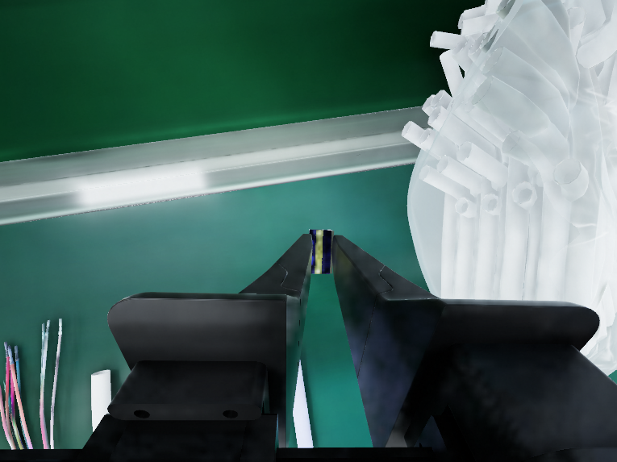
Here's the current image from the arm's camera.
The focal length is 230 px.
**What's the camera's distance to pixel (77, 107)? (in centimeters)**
19.3

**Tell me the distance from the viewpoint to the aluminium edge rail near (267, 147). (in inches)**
7.5

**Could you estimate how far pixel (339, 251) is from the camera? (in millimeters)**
93

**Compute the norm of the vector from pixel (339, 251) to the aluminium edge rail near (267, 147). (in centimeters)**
13.2

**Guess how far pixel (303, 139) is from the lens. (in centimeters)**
19.3

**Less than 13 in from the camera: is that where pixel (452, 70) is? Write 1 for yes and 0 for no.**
1

